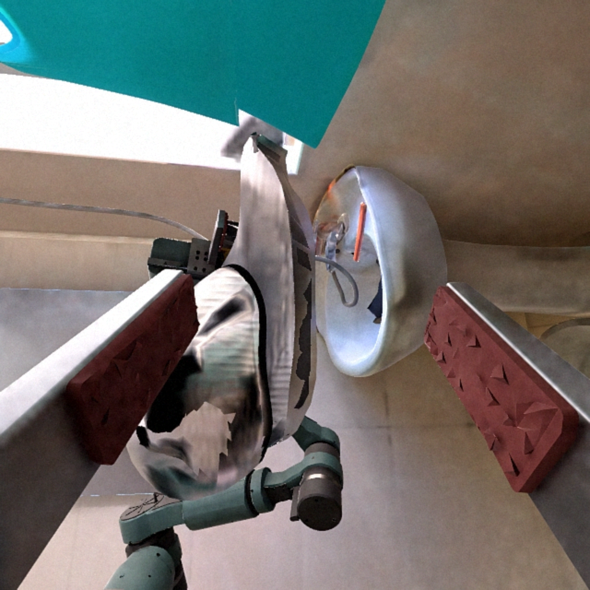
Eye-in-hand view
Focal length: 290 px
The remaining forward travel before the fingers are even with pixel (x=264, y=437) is 41 mm.
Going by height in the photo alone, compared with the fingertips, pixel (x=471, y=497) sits lower.
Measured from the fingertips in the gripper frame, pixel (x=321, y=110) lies 9 mm to the right, 77 mm up and 289 mm forward.
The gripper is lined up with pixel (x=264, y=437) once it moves 23 mm to the left and 104 mm down.
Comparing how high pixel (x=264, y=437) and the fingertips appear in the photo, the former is lower.
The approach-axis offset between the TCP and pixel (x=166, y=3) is 209 mm.
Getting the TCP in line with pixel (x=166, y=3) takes 107 mm to the left and 134 mm up.
